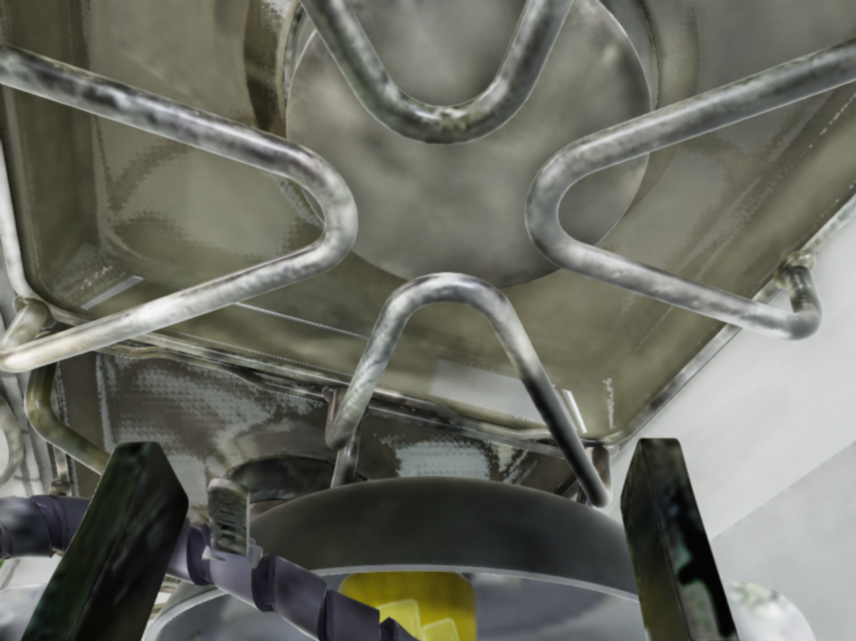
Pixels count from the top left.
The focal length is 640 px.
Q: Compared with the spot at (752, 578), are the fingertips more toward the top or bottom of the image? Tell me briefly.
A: The fingertips are closer to the top edge than the spot at (752, 578).
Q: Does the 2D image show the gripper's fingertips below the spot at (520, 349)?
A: Yes.
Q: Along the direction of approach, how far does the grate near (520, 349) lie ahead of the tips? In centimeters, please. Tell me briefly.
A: Roughly 3.5 cm.
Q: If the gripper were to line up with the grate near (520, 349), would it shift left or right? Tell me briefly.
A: Right, judging by the image.
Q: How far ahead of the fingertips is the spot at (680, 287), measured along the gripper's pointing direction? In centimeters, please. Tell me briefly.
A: 3.4 cm forward.
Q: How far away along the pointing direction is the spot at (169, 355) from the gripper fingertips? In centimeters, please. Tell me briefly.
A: That'd be 7.1 cm.
